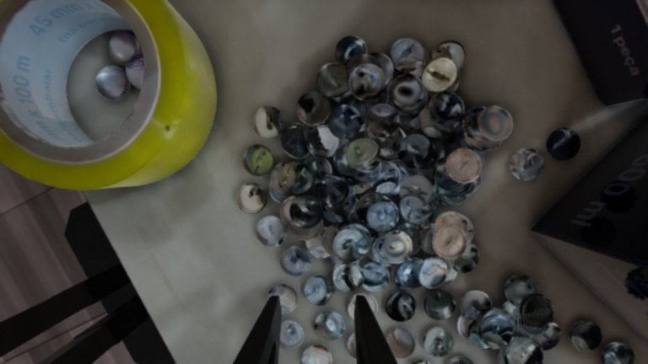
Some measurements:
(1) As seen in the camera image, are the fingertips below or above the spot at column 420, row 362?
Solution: above
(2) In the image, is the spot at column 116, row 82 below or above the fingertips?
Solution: above
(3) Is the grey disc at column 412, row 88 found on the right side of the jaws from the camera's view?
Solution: yes
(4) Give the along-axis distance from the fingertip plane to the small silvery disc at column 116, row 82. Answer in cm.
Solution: ~11.7 centimeters
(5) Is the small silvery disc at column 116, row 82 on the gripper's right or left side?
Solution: left
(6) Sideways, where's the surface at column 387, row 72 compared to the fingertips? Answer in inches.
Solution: 1.5 inches to the right
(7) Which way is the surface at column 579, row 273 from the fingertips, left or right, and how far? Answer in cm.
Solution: 16.0 centimeters to the right
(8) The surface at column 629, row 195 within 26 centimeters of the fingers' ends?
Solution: yes
